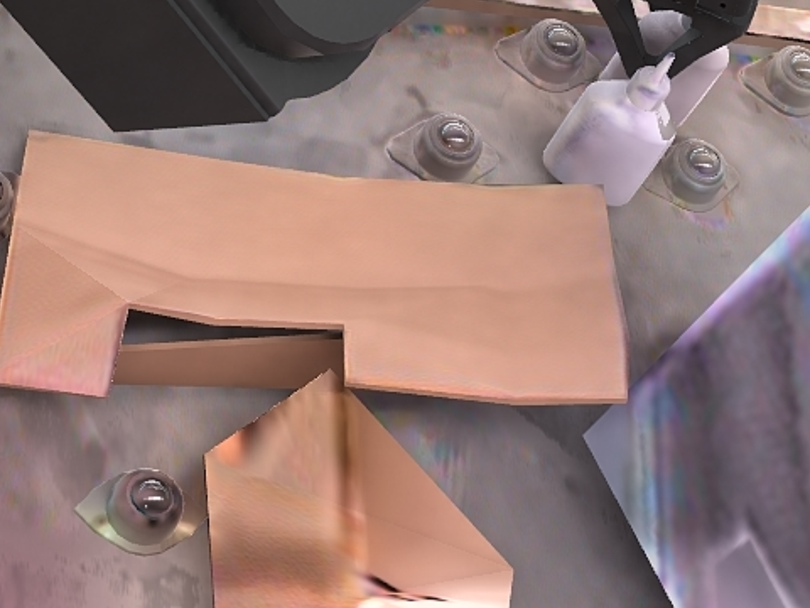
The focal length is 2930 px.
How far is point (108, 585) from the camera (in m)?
0.999
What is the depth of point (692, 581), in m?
1.046
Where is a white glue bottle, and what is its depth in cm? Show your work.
Location: (625, 130)
Edge pixels: (582, 94), (666, 150)
Size in pixels = sqrt((666 - 582)^2 + (150 - 94)^2) = 101 px
Actual size: about 4.0 cm
Depth = focal length * actual size / size in pixels = 2930 * 4.0 / 101 = 116.0 cm
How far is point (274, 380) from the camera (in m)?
1.061
